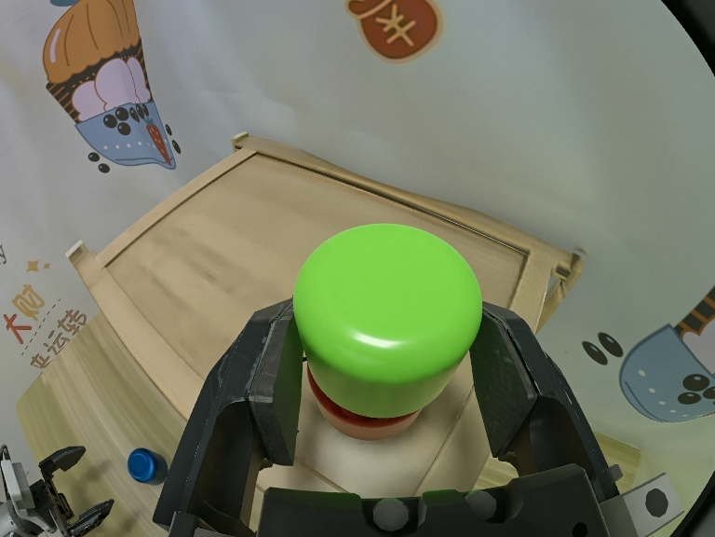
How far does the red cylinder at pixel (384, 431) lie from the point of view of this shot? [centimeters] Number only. 11.1
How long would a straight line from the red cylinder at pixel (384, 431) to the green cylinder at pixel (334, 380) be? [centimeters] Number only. 5.0
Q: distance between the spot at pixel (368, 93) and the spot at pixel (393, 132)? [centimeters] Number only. 3.3
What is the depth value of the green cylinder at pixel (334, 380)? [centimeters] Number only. 7.7
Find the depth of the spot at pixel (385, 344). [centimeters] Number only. 6.7
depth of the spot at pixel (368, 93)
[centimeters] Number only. 19.3
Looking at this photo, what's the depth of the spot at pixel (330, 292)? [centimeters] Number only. 7.7
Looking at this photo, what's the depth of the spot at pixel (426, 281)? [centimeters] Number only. 7.9
